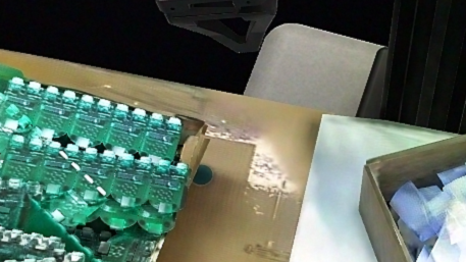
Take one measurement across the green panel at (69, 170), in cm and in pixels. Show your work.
True span: about 13.5 cm
Edge pixels: (3, 159), (187, 191)
Span in pixels = sqrt((187 - 3)^2 + (191 - 159)^2) = 187 px
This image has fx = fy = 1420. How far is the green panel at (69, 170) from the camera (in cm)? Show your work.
Depth = focal length * true span / span in pixels = 1420 * 13.5 / 187 = 102.5 cm
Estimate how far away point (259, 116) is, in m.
1.132
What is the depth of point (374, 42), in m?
2.053
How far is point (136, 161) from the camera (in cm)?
103.0
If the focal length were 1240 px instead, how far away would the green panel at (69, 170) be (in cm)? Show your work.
Depth = focal length * true span / span in pixels = 1240 * 13.5 / 187 = 89.5 cm
